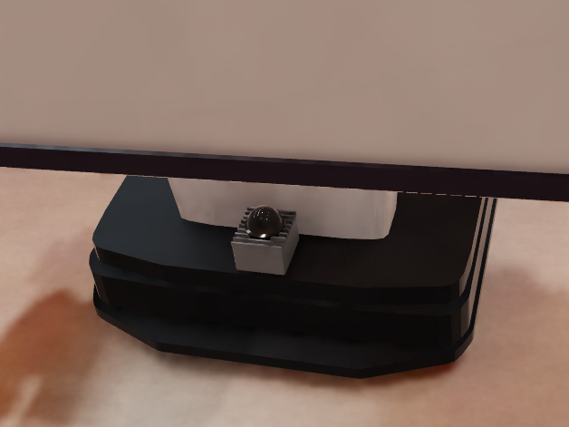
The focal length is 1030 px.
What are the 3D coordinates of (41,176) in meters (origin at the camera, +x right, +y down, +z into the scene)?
(-0.408, -0.062, 1.737)

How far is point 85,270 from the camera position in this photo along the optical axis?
1.541 m

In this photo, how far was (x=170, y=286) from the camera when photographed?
1355 millimetres

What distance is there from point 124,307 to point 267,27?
0.941 meters

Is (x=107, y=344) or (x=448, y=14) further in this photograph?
(x=107, y=344)

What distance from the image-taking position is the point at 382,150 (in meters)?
0.555

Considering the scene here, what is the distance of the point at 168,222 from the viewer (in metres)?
1.410

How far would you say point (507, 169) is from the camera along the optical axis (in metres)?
0.544

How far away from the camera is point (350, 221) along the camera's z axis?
132.4 centimetres

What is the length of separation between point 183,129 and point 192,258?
77.7 centimetres

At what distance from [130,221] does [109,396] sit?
0.239m

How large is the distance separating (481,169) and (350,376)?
0.783 meters

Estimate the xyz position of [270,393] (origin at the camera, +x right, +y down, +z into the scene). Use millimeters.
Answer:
(-18, 230, 1320)

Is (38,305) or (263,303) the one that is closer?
(263,303)

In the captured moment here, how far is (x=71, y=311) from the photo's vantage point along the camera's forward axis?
1.476 meters

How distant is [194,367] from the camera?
1368 millimetres

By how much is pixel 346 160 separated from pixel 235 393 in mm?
810

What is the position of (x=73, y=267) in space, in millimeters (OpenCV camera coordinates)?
(-315, 81, 1549)

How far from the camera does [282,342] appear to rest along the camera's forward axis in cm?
133.3

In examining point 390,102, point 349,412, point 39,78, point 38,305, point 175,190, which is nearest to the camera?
point 390,102

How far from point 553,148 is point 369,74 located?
10.2 cm

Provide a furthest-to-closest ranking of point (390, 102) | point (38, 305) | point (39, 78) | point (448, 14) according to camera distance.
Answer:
point (38, 305), point (39, 78), point (390, 102), point (448, 14)

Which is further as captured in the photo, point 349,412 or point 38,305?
point 38,305
